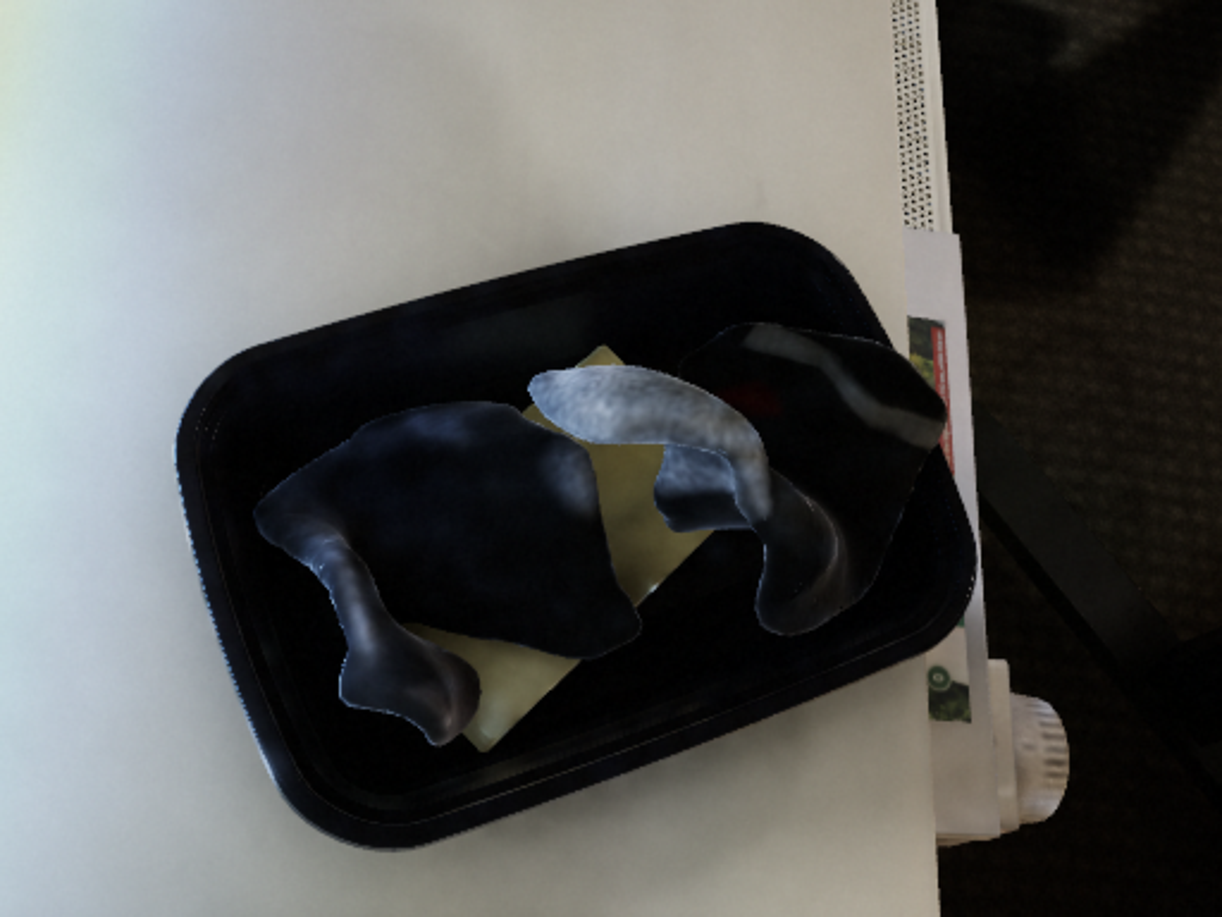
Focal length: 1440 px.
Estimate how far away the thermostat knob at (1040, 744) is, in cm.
66.6
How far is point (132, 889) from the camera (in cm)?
39.9
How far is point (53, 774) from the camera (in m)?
0.404
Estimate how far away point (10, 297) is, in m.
0.449
